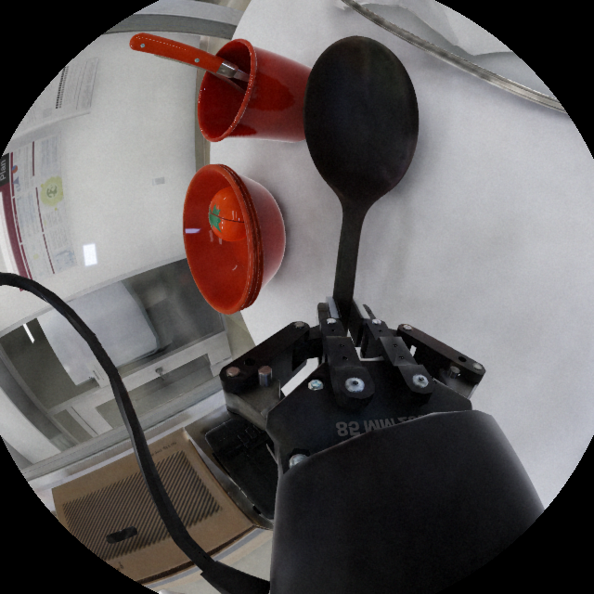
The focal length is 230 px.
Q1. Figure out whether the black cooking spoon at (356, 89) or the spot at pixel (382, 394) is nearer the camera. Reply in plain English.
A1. The spot at pixel (382, 394) is nearer.

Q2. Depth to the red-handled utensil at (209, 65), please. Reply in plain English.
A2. It's roughly 9.7 cm from the lens.

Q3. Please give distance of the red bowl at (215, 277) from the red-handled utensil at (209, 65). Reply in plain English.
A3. Approximately 24.3 cm.

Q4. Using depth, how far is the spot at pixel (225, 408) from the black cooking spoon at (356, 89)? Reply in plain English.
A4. Best guess: 81.0 cm.

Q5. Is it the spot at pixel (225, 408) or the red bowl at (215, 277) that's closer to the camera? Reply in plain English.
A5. That's the red bowl at (215, 277).

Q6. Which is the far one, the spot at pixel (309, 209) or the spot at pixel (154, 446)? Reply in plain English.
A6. Probably the spot at pixel (154, 446).

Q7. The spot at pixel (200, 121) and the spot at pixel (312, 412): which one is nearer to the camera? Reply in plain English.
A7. I'd say the spot at pixel (312, 412).

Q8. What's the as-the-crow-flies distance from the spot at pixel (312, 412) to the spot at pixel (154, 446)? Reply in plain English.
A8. It comes to 63.0 cm.

